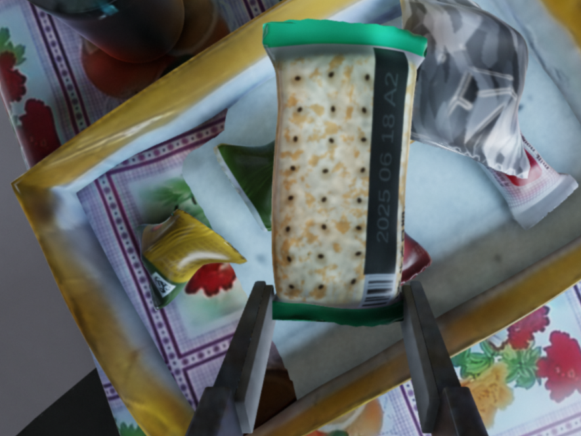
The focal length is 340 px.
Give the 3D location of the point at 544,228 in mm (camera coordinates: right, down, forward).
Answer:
(156, 6, 190)

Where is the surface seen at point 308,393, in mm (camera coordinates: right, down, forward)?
(13, 108, 214)

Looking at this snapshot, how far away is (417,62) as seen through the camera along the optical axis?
0.117m

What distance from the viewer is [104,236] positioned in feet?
0.745

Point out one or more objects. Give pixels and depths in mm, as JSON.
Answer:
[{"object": "yellow snack pouch", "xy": [176, 241], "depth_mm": 200}, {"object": "silver foil pack", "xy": [479, 93], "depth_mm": 158}, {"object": "cracker pack", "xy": [328, 119], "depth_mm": 118}]

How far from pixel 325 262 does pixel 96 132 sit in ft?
0.462

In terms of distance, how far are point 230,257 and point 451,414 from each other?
0.151 meters

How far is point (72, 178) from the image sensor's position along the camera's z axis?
0.216m

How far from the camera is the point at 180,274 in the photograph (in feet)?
0.666

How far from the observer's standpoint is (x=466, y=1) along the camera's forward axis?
0.568 ft

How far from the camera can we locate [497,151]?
165 mm

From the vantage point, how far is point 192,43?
22.3 cm

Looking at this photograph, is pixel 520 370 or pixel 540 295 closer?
pixel 540 295

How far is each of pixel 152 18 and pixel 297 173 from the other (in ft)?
0.453

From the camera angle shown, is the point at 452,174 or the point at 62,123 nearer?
the point at 452,174

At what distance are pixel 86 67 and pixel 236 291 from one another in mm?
167

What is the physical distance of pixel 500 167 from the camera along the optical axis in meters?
0.166

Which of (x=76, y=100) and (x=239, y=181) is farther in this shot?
(x=76, y=100)
